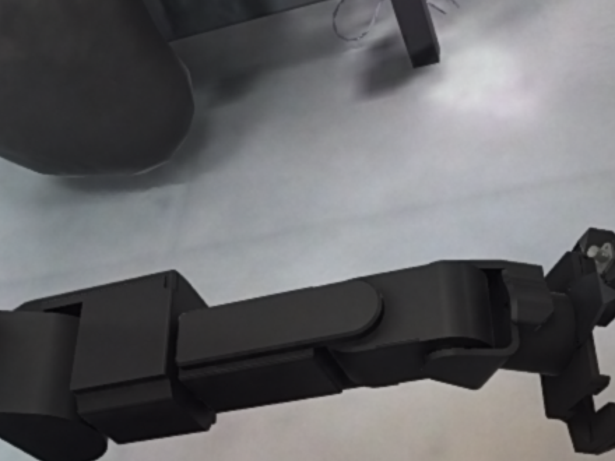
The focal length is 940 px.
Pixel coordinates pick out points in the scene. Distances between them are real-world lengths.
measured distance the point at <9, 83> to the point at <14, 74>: 2 centimeters
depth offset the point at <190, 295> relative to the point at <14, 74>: -101 centimeters
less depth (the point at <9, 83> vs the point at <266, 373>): the point at <266, 373>
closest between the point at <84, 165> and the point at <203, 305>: the point at <203, 305>
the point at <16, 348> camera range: 69 centimeters
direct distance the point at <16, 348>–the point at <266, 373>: 20 centimeters
